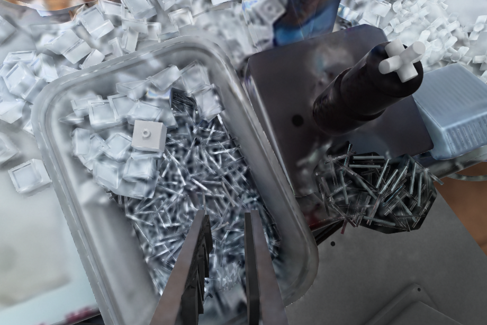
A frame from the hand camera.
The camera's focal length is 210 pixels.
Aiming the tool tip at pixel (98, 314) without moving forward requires 0.105 m left and 0.099 m down.
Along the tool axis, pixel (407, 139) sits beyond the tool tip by 0.078 m.
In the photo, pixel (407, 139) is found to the right of the gripper.
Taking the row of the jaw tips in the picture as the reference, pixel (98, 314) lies below it.
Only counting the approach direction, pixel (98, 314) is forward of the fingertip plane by 0.026 m.
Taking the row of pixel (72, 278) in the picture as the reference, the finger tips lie above it.
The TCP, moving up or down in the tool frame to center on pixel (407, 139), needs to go 0.029 m up.
